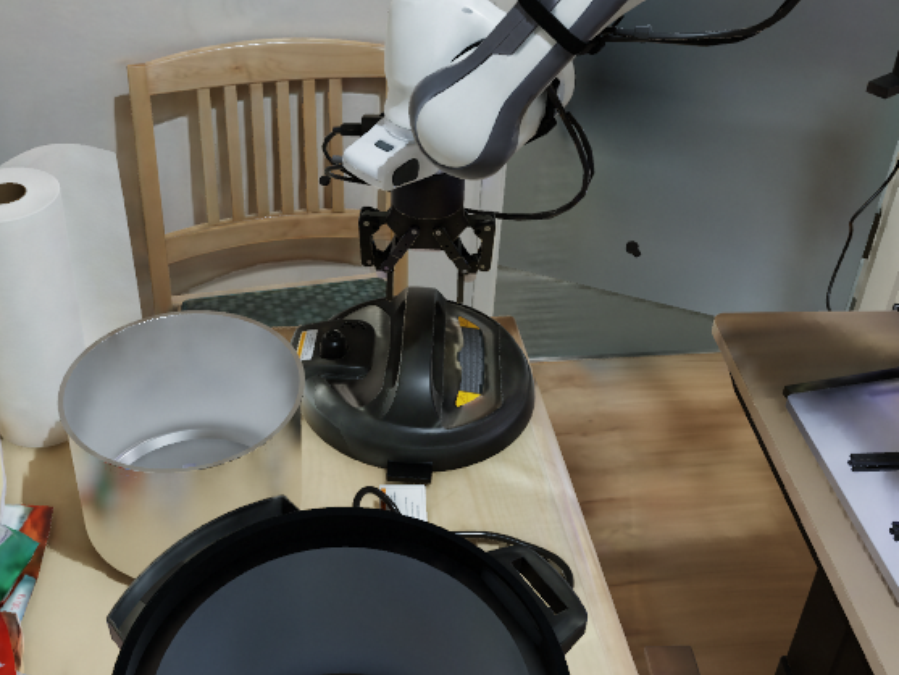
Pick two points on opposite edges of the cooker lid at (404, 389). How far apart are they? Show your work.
Physical size ≈ 25.6 cm
Endpoints: (310, 426), (518, 345)
Apparent size = √((518 - 310)² + (426 - 345)²) = 223 px
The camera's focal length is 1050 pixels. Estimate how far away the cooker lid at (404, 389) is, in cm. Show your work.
Distance from the camera = focal length × physical size / apparent size = 1050 × 25.6 / 223 = 120.5 cm
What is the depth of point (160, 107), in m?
1.84
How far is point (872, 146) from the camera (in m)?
2.23
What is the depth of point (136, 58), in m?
1.79
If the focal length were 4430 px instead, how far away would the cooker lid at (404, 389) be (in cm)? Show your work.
Distance from the camera = focal length × physical size / apparent size = 4430 × 25.6 / 223 = 508.6 cm
